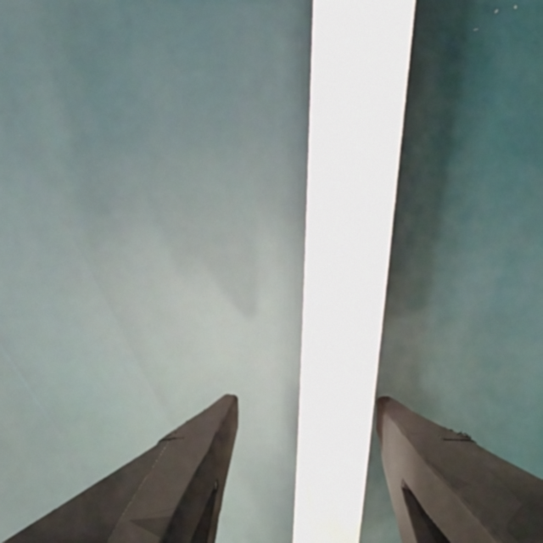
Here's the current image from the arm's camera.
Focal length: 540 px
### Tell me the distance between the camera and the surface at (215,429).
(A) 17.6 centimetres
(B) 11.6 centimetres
(B)

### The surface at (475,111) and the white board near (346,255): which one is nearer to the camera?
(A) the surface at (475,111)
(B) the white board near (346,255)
(B)

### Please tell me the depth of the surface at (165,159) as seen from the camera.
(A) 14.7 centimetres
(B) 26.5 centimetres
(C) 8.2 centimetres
(A)

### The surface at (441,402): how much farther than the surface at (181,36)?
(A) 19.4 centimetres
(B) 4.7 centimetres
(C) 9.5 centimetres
(B)

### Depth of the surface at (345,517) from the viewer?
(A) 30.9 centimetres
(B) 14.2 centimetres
(B)

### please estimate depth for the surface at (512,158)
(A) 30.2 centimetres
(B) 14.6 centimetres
(B)

